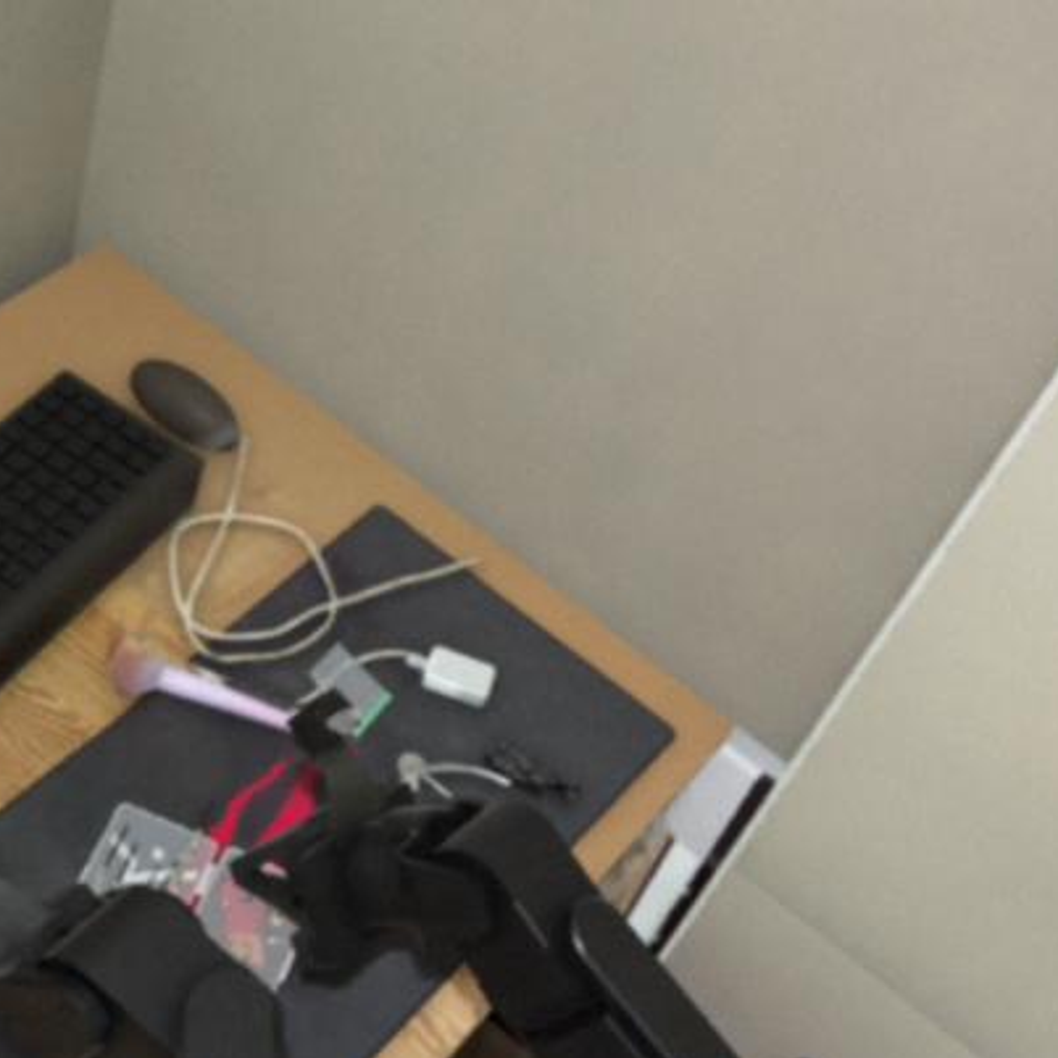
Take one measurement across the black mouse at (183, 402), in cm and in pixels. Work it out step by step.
True size ~ 9.2 cm
Opposite edges: (132, 368), (239, 440)
Size in the image = sqrt((239 - 132)**2 + (440 - 368)**2) = 129 px
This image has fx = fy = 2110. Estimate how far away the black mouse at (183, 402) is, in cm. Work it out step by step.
Depth = focal length * true size / size in the image = 2110 * 9.2 / 129 = 150.5 cm
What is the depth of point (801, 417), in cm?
131.1
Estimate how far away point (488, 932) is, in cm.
108.7
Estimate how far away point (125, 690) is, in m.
1.331
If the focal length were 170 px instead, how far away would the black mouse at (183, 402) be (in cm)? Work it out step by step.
Depth = focal length * true size / size in the image = 170 * 9.2 / 129 = 12.1 cm
